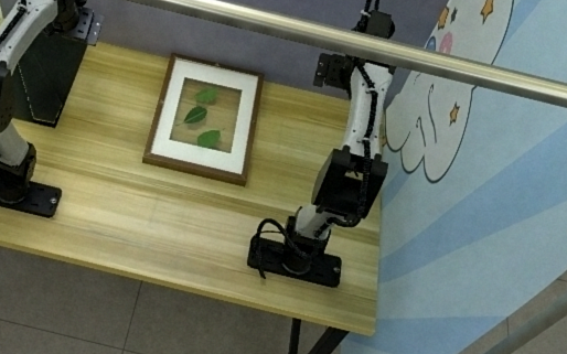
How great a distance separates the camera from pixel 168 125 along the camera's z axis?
65.36 inches

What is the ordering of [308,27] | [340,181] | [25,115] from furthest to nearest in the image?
1. [25,115]
2. [340,181]
3. [308,27]

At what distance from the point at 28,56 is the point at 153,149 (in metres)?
0.408

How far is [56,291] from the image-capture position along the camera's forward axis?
2.164 meters

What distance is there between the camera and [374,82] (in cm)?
122.5

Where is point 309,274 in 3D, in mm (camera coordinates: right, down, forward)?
(51, 203, 1540)

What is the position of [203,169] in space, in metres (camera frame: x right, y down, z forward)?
(-0.182, -0.018, 1.612)

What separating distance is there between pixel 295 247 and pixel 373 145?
315 mm

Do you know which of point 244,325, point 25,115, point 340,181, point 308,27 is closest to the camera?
point 308,27

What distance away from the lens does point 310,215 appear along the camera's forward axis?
4.398 ft

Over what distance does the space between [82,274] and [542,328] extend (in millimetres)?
1589

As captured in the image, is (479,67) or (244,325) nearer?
(479,67)

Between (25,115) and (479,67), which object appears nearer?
(479,67)

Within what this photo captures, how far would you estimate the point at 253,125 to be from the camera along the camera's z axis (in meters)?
1.712

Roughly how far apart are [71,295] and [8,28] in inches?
48.56

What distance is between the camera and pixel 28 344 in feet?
6.758

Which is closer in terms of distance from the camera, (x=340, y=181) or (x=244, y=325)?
(x=340, y=181)

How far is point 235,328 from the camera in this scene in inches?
88.46

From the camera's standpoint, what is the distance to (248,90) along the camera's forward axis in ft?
5.815

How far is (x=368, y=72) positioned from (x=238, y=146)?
0.521 m

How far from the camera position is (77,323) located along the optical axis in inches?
83.82

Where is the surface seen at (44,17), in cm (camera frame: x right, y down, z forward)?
(-41.3, -27.7, 119.0)

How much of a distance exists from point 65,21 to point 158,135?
0.390 metres
